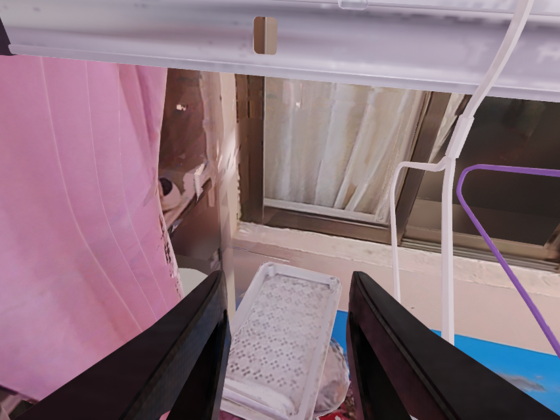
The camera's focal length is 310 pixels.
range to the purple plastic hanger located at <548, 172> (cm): 26.7
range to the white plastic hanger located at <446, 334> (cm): 14.8
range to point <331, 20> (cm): 17.6
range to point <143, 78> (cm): 39.5
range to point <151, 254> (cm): 51.5
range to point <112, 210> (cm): 39.3
